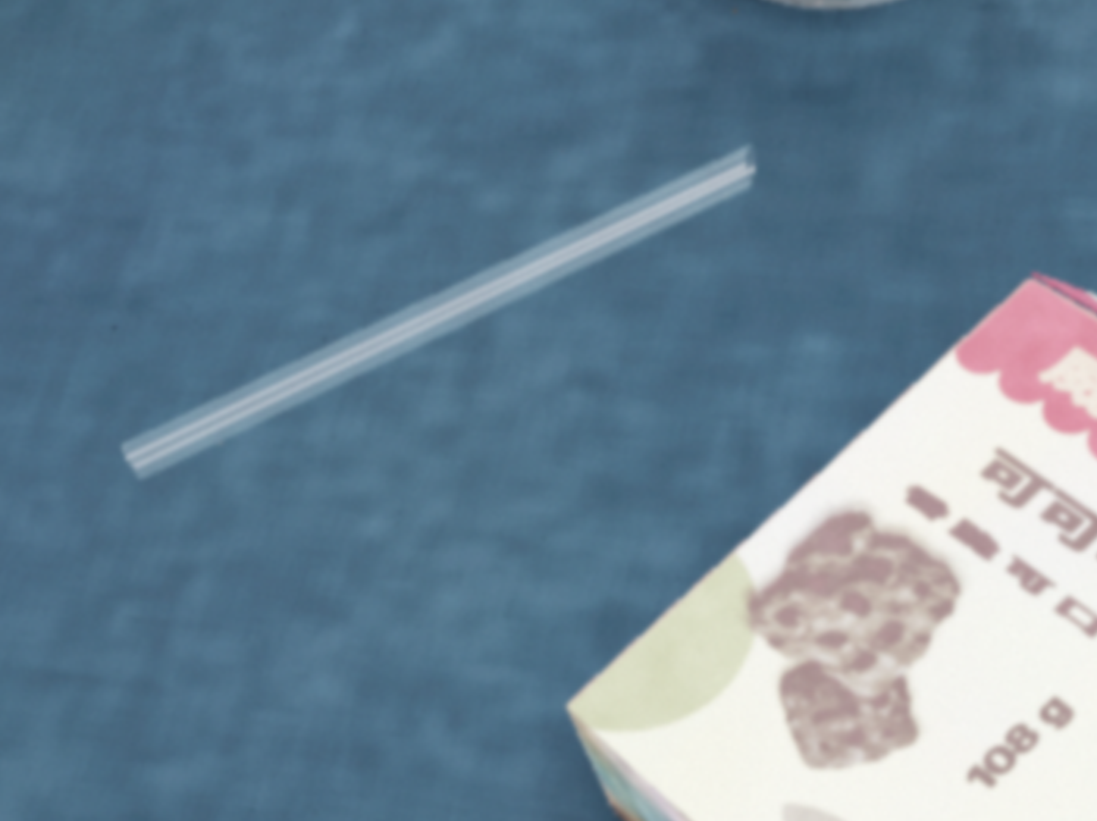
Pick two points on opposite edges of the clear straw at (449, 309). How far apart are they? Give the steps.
Actual size ≈ 18.2 cm
Opposite edges: (128, 463), (755, 163)
Apparent size = √((755 - 128)² + (463 - 163)²) = 695 px
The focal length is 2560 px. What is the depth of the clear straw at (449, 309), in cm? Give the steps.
Distance = focal length × actual size / apparent size = 2560 × 18.2 / 695 = 67.0 cm
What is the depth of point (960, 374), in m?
0.569
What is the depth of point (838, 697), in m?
0.526
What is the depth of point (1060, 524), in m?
0.538
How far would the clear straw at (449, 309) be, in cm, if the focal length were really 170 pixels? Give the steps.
Distance = focal length × actual size / apparent size = 170 × 18.2 / 695 = 4.5 cm
